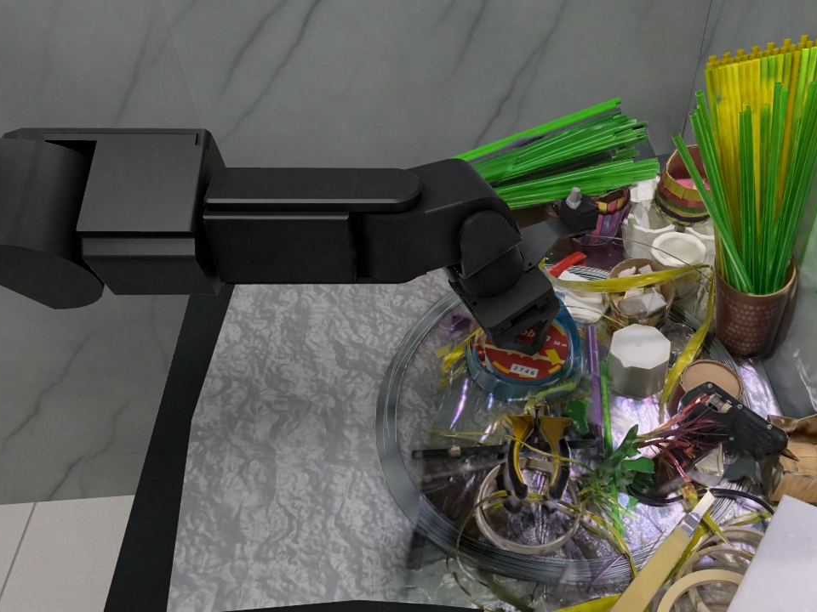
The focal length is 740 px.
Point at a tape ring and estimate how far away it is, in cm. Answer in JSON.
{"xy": [516, 546], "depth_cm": 58.8}
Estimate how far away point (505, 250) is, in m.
0.575
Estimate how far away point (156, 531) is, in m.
0.618
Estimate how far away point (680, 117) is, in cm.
93.6
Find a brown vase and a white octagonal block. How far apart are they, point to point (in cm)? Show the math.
Brown vase: at (759, 318), depth ≈ 68.3 cm
White octagonal block: at (640, 372), depth ≈ 67.7 cm
Difference across the image ≈ 12.1 cm
Depth difference = 68.3 - 67.7 = 0.6 cm
Distance = sqrt(difference across the image^2 + depth difference^2) = sqrt(12.1^2 + 0.6^2) = 12.1 cm
